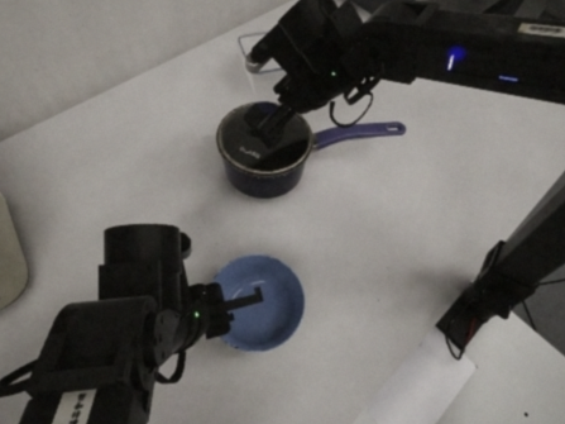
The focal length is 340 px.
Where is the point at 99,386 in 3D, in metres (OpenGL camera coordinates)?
(-0.094, -0.089, -0.171)

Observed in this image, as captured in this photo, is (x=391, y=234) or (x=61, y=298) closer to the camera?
(x=61, y=298)

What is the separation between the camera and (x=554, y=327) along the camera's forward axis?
134.3 centimetres

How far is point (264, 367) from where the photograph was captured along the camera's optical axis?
510mm

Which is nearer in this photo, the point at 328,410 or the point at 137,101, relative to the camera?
the point at 328,410

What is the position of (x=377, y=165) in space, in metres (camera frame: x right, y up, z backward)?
(0.197, 0.097, -0.717)

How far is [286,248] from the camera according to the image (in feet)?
1.999

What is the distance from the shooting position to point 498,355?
0.566 metres

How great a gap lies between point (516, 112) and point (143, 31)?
870 mm

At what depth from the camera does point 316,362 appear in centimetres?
51.9

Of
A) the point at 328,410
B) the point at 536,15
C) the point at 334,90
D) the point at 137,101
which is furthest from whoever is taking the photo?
the point at 536,15

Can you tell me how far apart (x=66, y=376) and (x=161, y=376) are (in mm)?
132

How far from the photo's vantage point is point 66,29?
0.633 meters

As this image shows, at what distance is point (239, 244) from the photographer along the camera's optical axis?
1.989 ft

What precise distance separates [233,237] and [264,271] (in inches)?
4.80

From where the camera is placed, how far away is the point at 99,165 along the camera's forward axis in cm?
66.8

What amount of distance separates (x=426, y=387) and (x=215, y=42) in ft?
2.875
